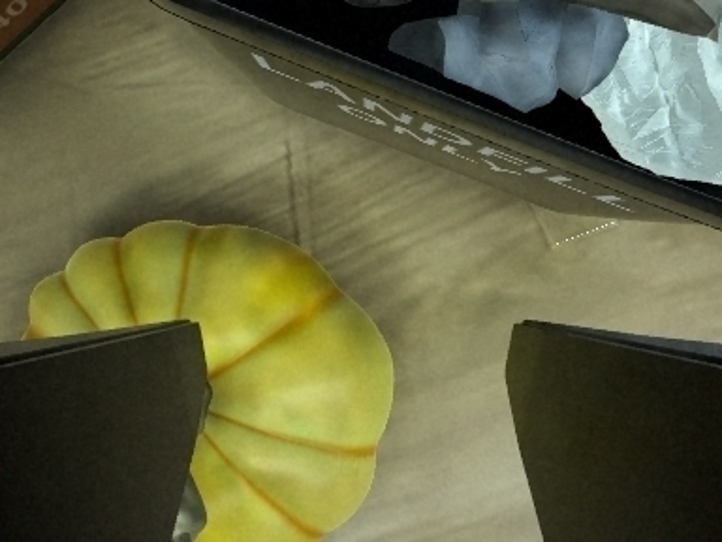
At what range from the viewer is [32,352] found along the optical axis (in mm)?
63

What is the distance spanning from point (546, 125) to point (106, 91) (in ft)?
0.566

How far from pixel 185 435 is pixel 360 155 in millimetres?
215

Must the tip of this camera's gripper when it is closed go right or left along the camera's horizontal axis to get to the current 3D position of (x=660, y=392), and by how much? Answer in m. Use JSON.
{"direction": "right", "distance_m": 0.026}

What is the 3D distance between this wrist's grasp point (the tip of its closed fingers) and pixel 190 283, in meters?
0.139

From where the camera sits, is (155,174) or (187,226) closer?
(187,226)

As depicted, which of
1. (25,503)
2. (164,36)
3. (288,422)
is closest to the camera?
(25,503)

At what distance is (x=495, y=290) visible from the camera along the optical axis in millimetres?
313

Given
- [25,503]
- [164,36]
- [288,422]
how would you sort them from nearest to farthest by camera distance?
[25,503]
[288,422]
[164,36]

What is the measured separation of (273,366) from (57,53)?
6.28 inches

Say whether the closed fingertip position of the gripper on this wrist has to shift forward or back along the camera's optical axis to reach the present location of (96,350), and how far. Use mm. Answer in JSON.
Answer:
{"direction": "back", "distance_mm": 48}

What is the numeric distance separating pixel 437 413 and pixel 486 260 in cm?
6.3

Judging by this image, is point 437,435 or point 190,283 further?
point 437,435

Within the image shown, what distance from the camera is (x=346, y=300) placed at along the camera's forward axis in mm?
267

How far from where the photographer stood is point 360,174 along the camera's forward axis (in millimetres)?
311

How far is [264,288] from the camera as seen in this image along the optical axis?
0.819ft

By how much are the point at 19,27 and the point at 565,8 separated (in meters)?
0.204

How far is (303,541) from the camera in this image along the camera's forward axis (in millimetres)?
259

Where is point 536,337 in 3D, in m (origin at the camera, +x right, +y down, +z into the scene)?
(0.023, 0.009, 0.104)

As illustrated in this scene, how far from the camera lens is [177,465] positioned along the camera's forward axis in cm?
10.5

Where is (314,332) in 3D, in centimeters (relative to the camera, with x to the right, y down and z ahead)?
(-1.5, 1.9, 25.2)

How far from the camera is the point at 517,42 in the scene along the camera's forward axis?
18.0 centimetres

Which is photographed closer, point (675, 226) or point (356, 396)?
point (356, 396)

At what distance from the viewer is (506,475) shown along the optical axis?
31.5cm

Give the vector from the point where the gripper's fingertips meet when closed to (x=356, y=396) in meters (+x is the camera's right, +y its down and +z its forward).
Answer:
(-0.001, 0.029, 0.131)

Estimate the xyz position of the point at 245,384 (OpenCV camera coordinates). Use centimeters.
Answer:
(-3.6, 3.5, 24.6)

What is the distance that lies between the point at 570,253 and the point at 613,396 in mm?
244
